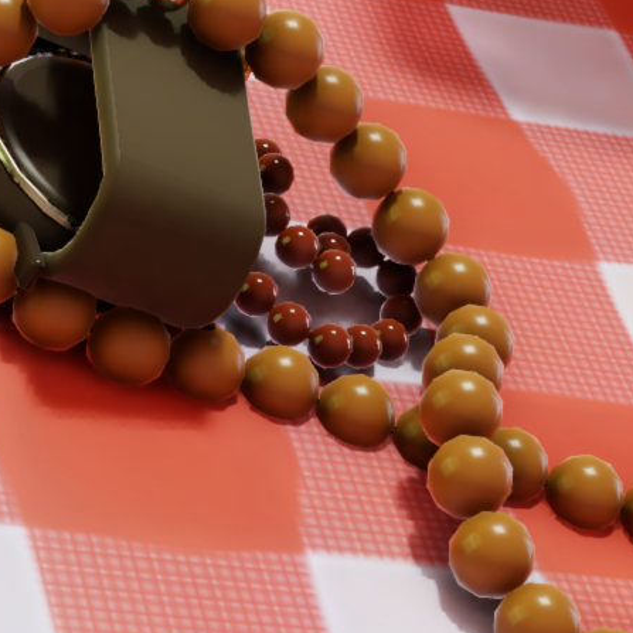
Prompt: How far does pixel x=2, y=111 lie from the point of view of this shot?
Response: 29.7 cm

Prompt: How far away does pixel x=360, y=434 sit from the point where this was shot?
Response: 29.8 cm

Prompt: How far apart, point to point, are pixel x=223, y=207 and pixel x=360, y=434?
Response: 2.8 cm

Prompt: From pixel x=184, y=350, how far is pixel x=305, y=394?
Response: 1.3 cm

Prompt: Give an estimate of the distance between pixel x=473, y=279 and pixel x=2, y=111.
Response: 5.2 cm

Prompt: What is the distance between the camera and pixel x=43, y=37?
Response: 31.5 cm

